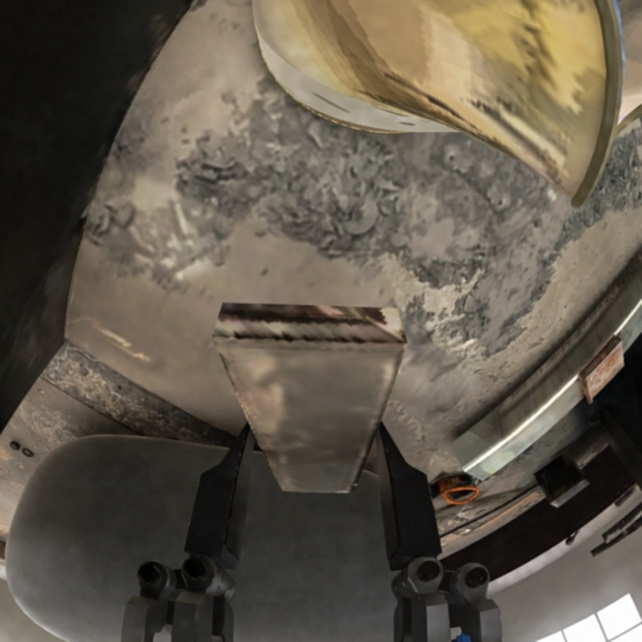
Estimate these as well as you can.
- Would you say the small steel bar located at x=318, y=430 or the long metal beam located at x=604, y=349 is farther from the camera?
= long metal beam
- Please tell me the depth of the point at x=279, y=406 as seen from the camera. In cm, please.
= 10
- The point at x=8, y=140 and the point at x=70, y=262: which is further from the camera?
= point at x=70, y=262
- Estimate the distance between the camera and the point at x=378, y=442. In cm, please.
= 11
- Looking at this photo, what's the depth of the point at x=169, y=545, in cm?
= 18
